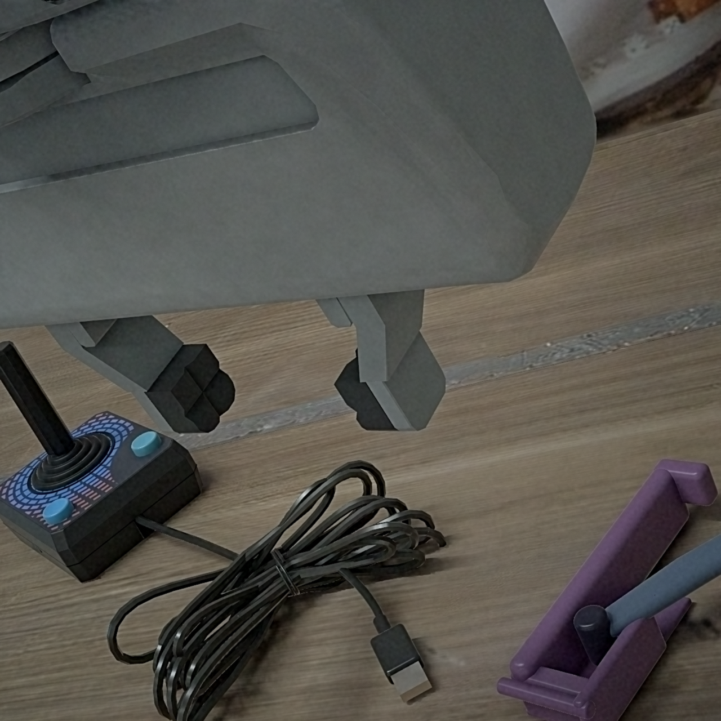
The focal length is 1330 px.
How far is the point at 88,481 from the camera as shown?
68.6 centimetres

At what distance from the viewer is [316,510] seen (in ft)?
1.926

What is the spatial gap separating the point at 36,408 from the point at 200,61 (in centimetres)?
48.7

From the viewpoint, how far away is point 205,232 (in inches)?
10.36

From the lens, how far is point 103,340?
33.5 cm

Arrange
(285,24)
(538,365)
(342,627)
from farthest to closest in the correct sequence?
1. (538,365)
2. (342,627)
3. (285,24)

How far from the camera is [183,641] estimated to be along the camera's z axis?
521mm

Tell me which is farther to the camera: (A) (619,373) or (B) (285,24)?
(A) (619,373)

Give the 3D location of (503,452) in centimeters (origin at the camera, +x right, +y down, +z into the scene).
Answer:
(6.6, 4.2, 61.0)

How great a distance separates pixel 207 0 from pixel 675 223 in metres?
0.559

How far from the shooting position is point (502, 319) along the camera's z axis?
720 millimetres

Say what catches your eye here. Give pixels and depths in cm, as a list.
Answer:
- coiled black cable (263,595): 56.1 cm
- black joystick (126,464): 68.4 cm

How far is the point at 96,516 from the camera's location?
2.168ft

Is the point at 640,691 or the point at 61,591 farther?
the point at 61,591

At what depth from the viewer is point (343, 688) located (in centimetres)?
51.8

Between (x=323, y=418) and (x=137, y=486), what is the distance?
105mm

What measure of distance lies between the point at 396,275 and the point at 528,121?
0.127 feet

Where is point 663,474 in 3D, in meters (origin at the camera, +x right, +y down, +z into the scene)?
(0.115, 0.043, 0.504)
